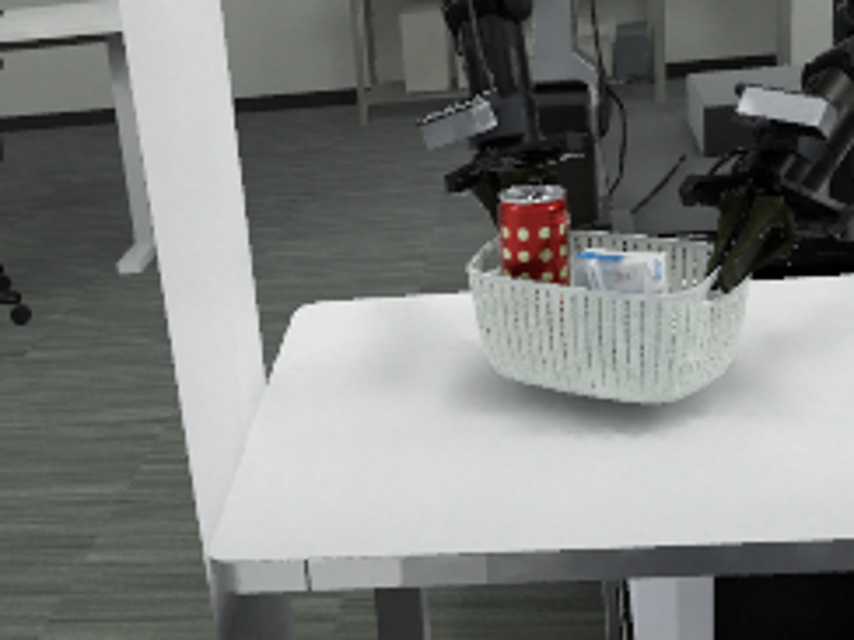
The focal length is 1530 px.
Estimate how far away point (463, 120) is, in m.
1.271
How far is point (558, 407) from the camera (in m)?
1.274
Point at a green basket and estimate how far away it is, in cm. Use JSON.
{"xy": [673, 375], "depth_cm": 118.5}
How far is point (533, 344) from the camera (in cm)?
123.8
